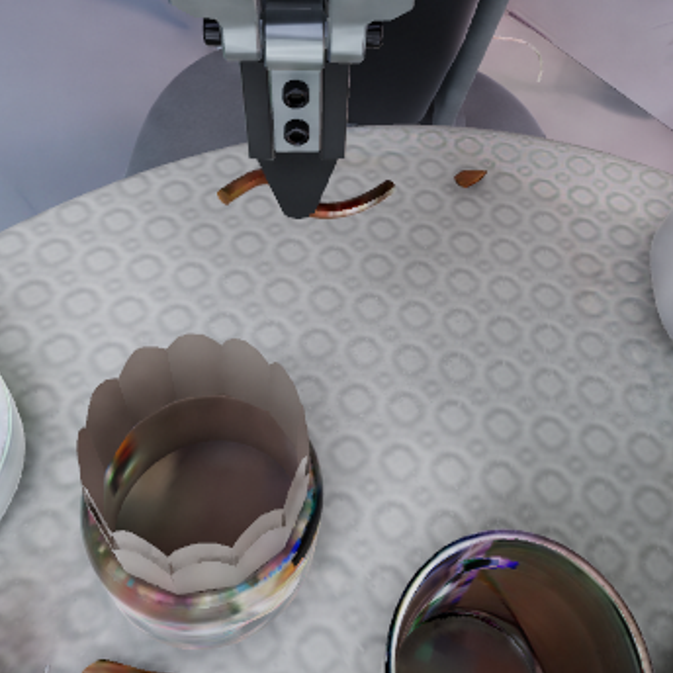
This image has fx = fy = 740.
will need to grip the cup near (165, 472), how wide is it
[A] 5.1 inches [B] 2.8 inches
B
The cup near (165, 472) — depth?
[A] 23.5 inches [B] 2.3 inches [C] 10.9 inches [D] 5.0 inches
C
